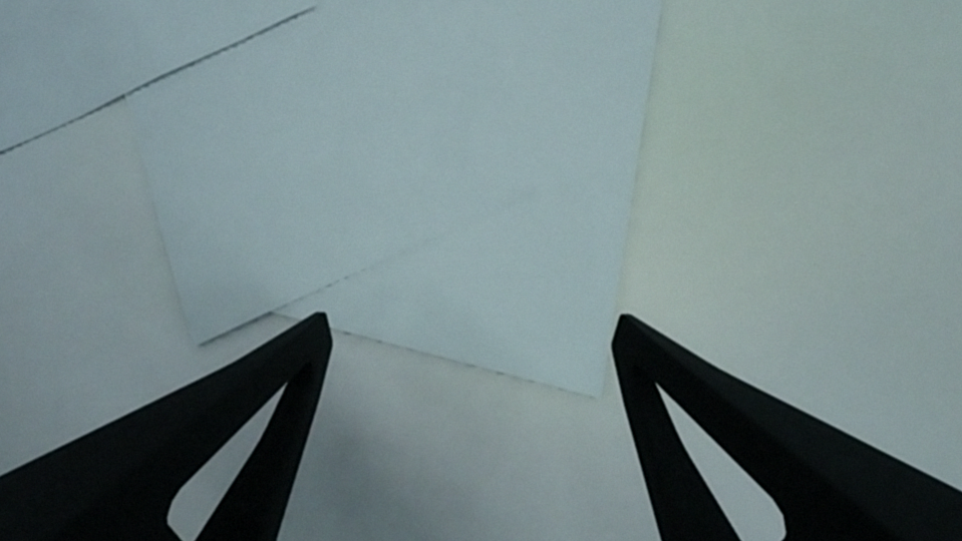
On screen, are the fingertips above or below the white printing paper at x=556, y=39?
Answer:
below
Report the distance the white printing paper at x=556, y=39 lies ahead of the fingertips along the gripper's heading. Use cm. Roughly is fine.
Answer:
19
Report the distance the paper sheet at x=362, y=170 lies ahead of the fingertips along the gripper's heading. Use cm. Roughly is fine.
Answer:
12
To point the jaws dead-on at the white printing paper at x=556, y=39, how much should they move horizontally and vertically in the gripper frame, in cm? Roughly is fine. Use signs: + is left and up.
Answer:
(-5, 7)
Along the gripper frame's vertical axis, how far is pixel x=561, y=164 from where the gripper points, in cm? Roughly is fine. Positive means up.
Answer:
1
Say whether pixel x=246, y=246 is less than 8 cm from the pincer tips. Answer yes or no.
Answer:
no
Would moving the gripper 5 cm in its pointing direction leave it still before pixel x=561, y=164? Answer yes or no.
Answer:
yes
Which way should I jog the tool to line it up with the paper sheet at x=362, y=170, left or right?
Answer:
left
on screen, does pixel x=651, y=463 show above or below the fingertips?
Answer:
below
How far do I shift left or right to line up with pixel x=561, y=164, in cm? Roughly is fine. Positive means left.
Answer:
-5
